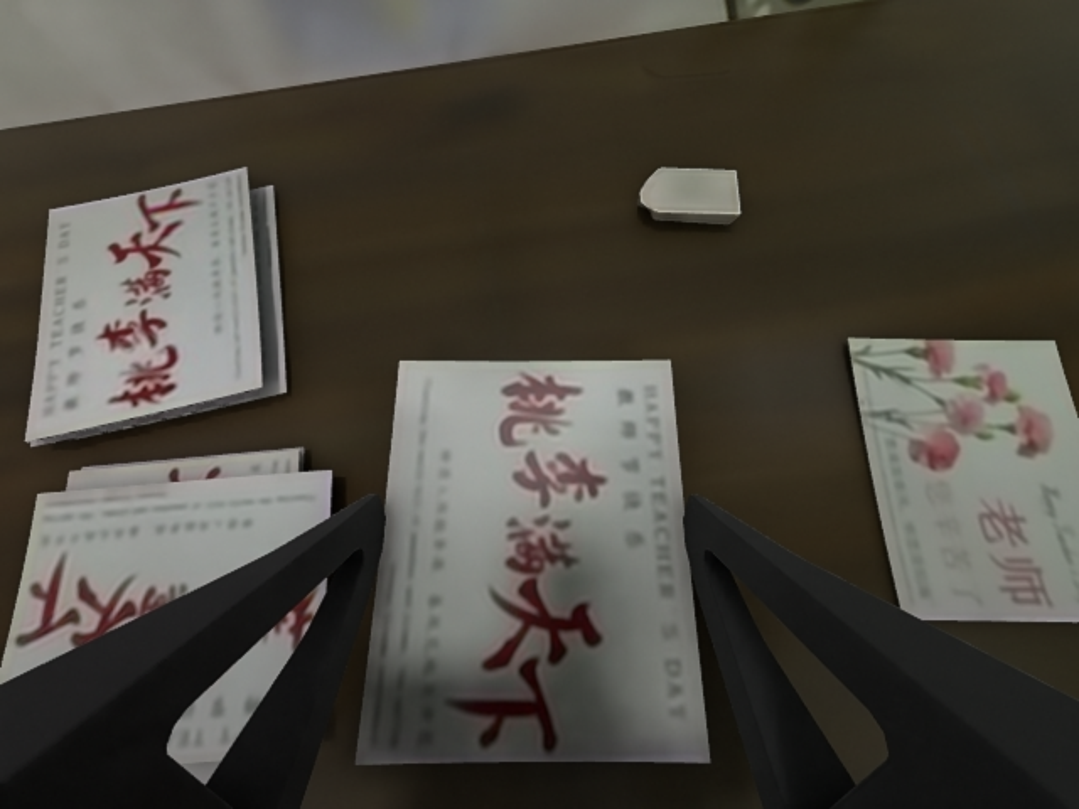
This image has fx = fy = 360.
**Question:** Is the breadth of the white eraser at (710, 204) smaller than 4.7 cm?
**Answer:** yes

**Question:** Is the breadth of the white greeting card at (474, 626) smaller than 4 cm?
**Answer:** no

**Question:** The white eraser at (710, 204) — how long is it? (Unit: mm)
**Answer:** 46

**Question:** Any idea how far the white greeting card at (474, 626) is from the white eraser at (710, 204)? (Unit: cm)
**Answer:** 19.4

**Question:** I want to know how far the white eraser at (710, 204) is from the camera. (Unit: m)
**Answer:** 0.166

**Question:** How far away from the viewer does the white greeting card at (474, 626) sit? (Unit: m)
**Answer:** 0.101

